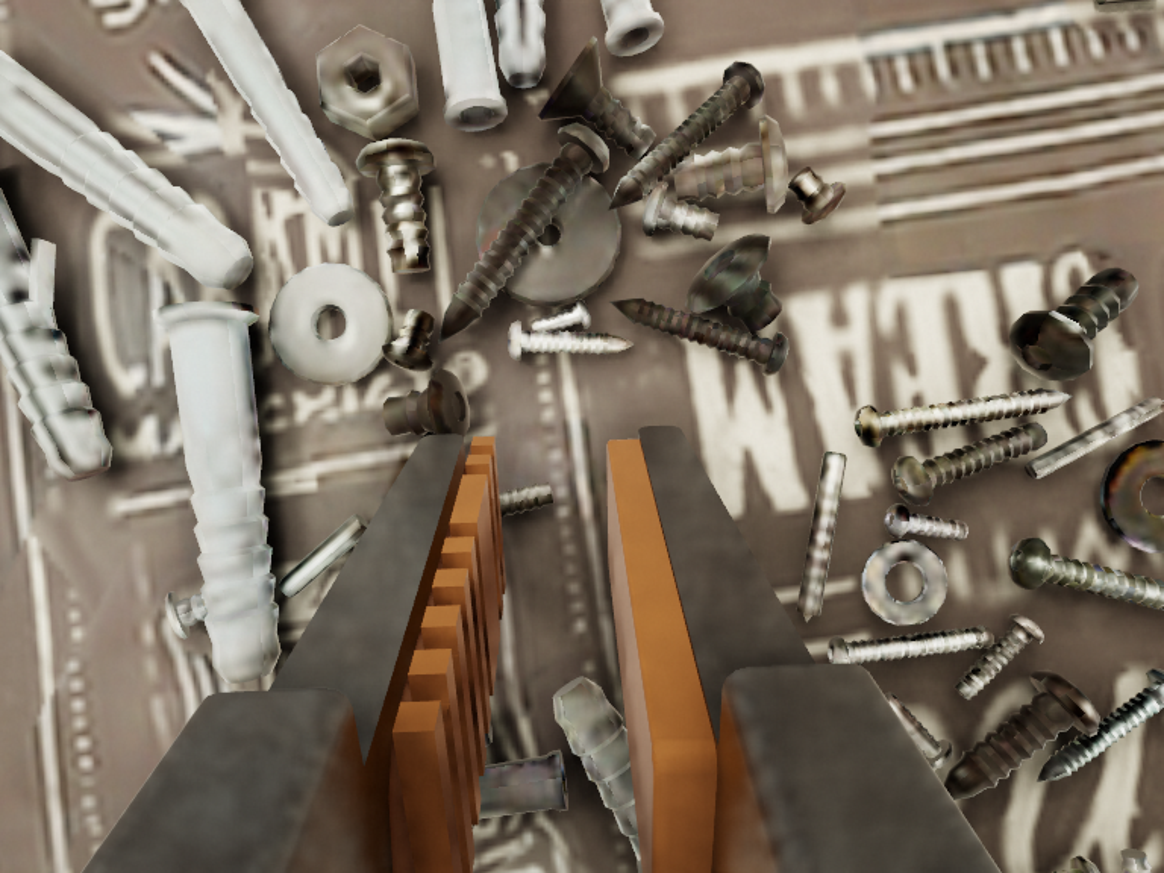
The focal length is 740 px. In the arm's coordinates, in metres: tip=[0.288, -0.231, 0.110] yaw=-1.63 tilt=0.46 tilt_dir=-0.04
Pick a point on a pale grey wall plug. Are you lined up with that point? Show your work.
Pale grey wall plug: pixel (513, 25)
Going straight down, the gripper lands at: (557, 501)
Error right in the picture: about -0.002 m
Error up in the picture: about 0.052 m
Picture right, in the arm's axes = (cos(yaw), sin(yaw)) = (cos(-1.63), sin(-1.63)) = (-0.059, -0.998)
Picture up, in the arm's axes = (-sin(yaw), cos(yaw)) = (0.998, -0.059)
Move = error right * picture right + error up * picture up = -0.002 * (-0.059, -0.998) + 0.052 * (0.998, -0.059) = (0.052, -0.001) m
New position = tip + move = (0.288, -0.231) + (0.052, -0.001) = (0.340, -0.232) m
Distance to move = sqrt(0.052^2 + (-0.001)^2) = 0.052 m
Lined up (within 0.02 m)? 0.052 >= 0.02, so no
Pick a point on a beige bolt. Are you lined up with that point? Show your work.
Beige bolt: pixel (729, 178)
Going straight down, the gripper lands at: (557, 501)
Error right in the picture: about 0.020 m
Error up in the picture: about 0.034 m
Picture right, in the arm's axes = (cos(yaw), sin(yaw)) = (cos(-1.63), sin(-1.63)) = (-0.059, -0.998)
Picture up, in the arm's axes = (-sin(yaw), cos(yaw)) = (0.998, -0.059)
Move = error right * picture right + error up * picture up = 0.020 * (-0.059, -0.998) + 0.034 * (0.998, -0.059) = (0.033, -0.022) m
New position = tip + move = (0.288, -0.231) + (0.033, -0.022) = (0.321, -0.253) m
Distance to move = sqrt(0.033^2 + (-0.022)^2) = 0.040 m
Lined up (within 0.02 m)? 0.040 >= 0.02, so no
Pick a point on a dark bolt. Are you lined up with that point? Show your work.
Dark bolt: pixel (746, 302)
Going straight down, the gripper lands at: (557, 501)
Error right in the picture: about 0.022 m
Error up in the picture: about 0.020 m
Picture right, in the arm's axes = (cos(yaw), sin(yaw)) = (cos(-1.63), sin(-1.63)) = (-0.059, -0.998)
Picture up, in the arm's axes = (-sin(yaw), cos(yaw)) = (0.998, -0.059)
Move = error right * picture right + error up * picture up = 0.022 * (-0.059, -0.998) + 0.020 * (0.998, -0.059) = (0.019, -0.023) m
New position = tip + move = (0.288, -0.231) + (0.019, -0.023) = (0.307, -0.254) m
Distance to move = sqrt(0.019^2 + (-0.023)^2) = 0.030 m
Lined up (within 0.02 m)? 0.030 >= 0.02, so no
